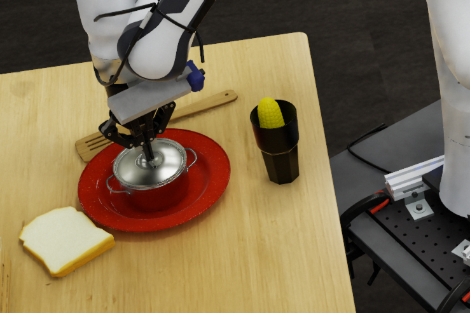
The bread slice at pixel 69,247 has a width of 0.11 meters.
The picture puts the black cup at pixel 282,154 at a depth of 2.06 meters.
